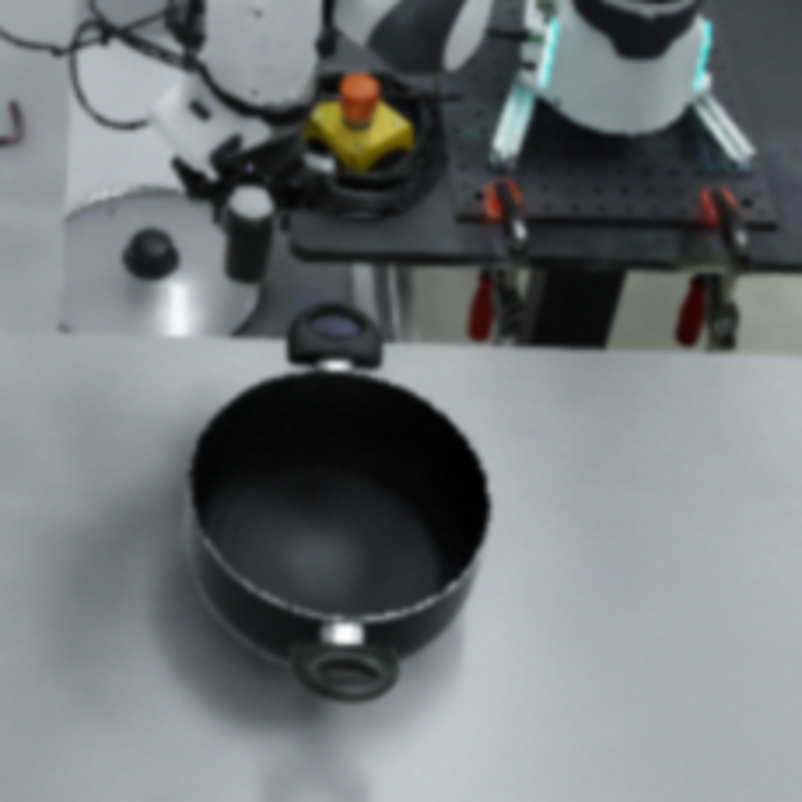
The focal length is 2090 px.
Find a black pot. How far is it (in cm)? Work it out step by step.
Position in the image: (288, 481)
Edge pixels: (224, 403), (454, 621)
Size in pixels = sqrt((454 - 224)^2 + (621 - 403)^2) = 317 px
Physical size ≈ 25.8 cm
Distance = focal length * physical size / size in pixels = 2090 * 25.8 / 317 = 170.1 cm
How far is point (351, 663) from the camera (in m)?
1.553
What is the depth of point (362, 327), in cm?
178.9
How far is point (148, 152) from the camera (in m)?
2.352
